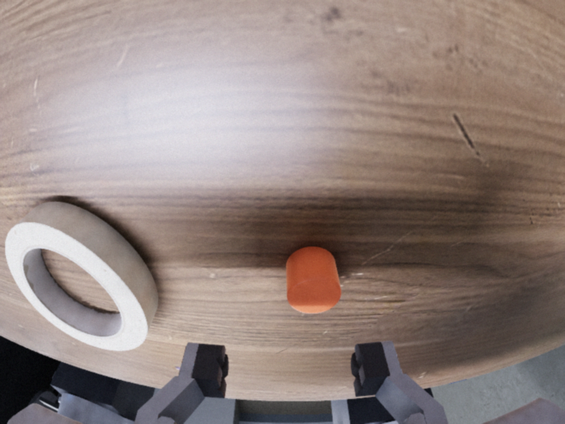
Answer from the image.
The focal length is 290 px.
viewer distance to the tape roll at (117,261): 5.2 in.
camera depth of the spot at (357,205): 5.3 in.
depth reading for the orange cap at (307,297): 5.3 in.
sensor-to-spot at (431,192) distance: 5.1 in.
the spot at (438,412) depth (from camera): 2.7 in.
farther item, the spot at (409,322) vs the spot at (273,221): The spot at (409,322).
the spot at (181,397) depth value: 3.2 in.
